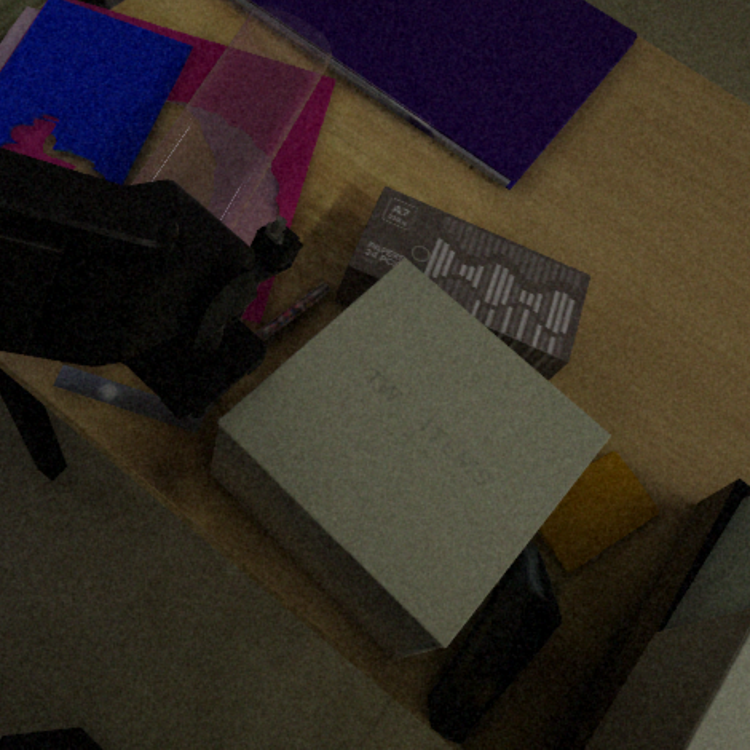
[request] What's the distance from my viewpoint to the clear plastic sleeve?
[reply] 632 millimeters
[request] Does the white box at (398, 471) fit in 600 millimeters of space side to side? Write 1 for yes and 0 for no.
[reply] 1
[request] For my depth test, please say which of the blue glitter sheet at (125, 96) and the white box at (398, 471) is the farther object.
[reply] the blue glitter sheet
